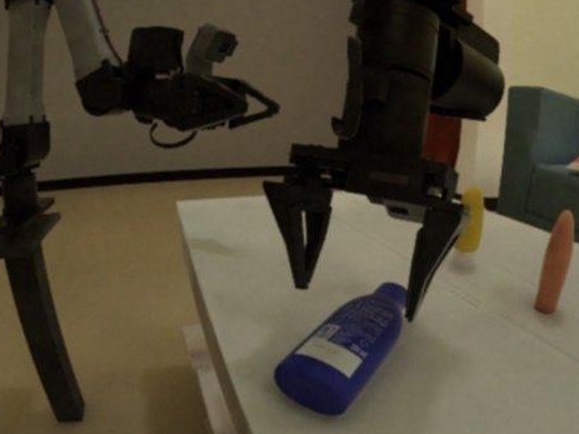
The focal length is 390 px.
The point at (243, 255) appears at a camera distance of 46.9 cm.
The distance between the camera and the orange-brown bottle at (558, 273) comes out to 29.6 cm.
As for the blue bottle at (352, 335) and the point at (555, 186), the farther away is the point at (555, 186).
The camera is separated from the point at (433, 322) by 31.4 cm.
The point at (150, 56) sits 46.5 cm from the camera.
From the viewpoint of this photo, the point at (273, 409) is 21.5 cm away.
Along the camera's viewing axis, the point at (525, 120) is 127.9 cm out.
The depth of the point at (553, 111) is 122.8 cm.
